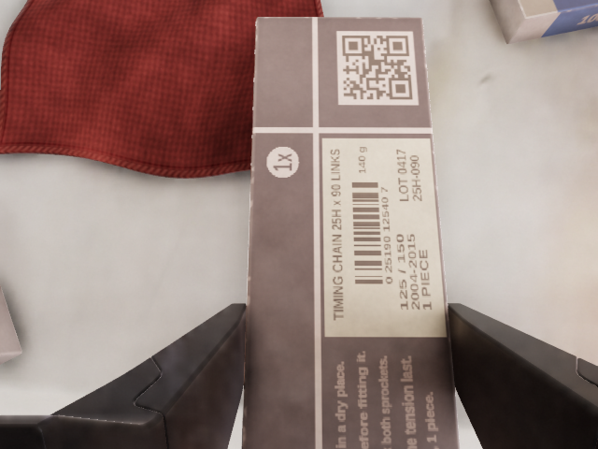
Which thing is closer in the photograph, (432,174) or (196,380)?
(196,380)

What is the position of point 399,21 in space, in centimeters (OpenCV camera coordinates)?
(3.0, -6.0, 12.5)

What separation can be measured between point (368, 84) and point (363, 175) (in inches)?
1.08

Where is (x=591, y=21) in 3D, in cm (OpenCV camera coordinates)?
(11.8, -8.2, 17.0)

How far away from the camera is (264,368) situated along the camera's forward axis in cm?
9.9

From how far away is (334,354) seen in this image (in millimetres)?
100

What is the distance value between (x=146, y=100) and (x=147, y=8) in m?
0.044

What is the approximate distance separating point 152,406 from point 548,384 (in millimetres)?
60

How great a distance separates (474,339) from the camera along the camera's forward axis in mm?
89

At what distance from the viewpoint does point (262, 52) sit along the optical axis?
0.122m

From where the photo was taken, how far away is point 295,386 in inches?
3.87

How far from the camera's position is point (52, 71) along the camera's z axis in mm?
166

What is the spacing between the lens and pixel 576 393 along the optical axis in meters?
0.062

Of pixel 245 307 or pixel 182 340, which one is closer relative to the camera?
pixel 182 340

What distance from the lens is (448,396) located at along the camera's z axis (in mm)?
98

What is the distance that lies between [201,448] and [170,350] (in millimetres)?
18

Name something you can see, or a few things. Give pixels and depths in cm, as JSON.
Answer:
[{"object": "brown box", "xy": [375, 204], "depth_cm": 11.0}]

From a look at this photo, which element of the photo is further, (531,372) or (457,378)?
(457,378)
